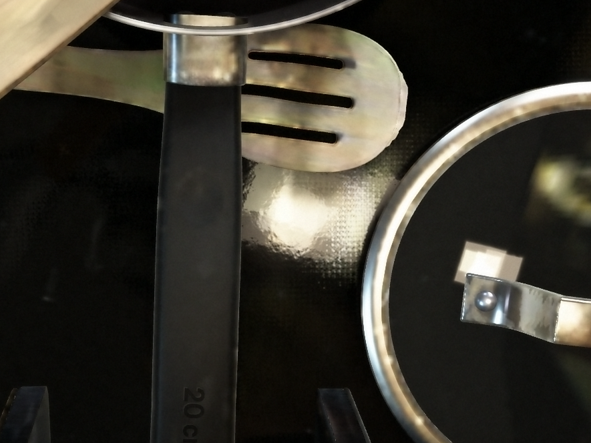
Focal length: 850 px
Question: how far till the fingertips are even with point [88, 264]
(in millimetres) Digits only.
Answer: 179

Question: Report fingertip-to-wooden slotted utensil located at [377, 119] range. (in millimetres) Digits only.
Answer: 191

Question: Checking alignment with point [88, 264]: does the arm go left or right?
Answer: left

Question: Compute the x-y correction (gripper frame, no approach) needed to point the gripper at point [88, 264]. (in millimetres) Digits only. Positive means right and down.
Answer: (-41, 19)

